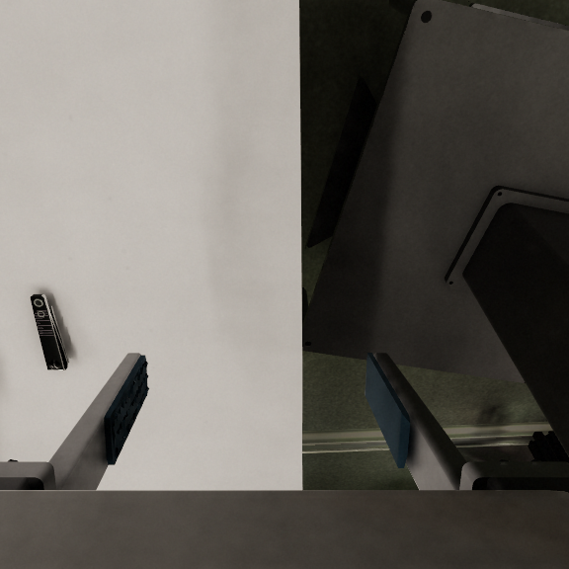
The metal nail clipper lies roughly 14.8 centimetres from the fingertips.
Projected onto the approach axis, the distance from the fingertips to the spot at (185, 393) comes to 11.3 centimetres.
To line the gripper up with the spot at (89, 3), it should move 6.8 centimetres to the left and 15.1 centimetres up.
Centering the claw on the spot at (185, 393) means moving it 5.0 centimetres to the left and 6.8 centimetres down.
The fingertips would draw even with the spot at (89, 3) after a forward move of 2.4 centimetres.
